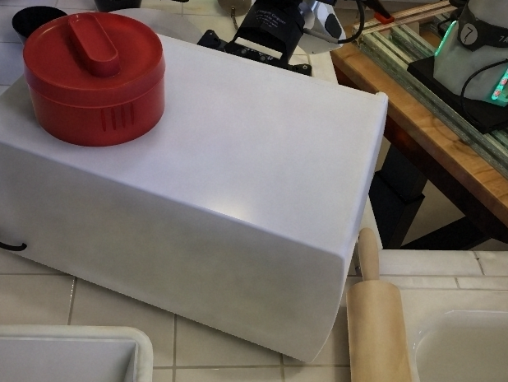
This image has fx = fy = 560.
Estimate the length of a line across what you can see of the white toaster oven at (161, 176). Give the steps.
Real size ≈ 27.4 cm
Edge pixels: (130, 297), (196, 44)
Apparent size = √((196 - 130)² + (297 - 44)²) = 261 px
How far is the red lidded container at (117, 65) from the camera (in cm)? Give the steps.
Real size ≈ 11.4 cm
Edge pixels: (25, 79), (164, 79)
Apparent size = 164 - 25 = 139 px
Distance = focal length · real size / apparent size = 560 · 11.4 / 139 = 45.9 cm
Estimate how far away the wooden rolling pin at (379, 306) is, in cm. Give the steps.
Real size ≈ 5.7 cm
Edge pixels: (347, 308), (402, 305)
Apparent size = √((402 - 347)² + (308 - 305)²) = 55 px
Distance = focal length · real size / apparent size = 560 · 5.7 / 55 = 58.0 cm
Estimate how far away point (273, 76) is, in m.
0.580
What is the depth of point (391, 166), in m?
1.211
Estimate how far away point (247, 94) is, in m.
0.557
